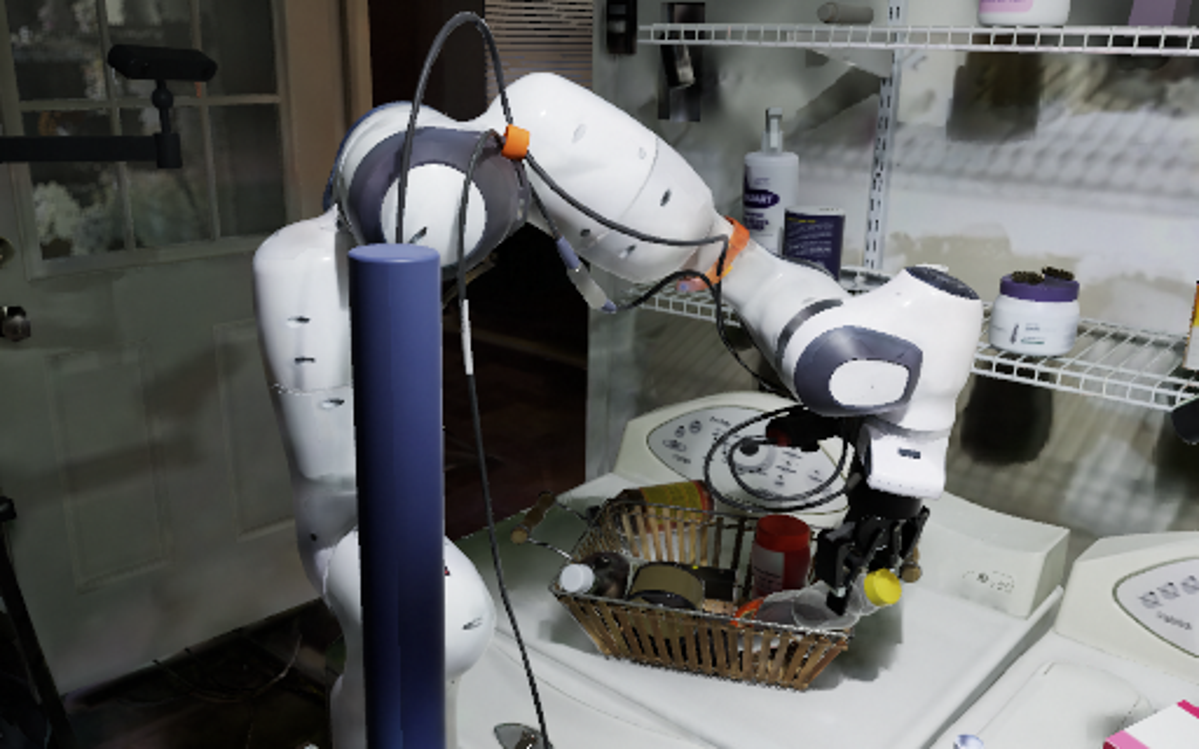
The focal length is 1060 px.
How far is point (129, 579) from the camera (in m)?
2.361
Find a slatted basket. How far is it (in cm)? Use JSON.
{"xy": [806, 668], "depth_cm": 112.2}
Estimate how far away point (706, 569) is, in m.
1.311
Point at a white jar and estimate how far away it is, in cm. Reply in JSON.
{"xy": [1054, 335], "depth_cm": 127.0}
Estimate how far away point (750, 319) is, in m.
0.988
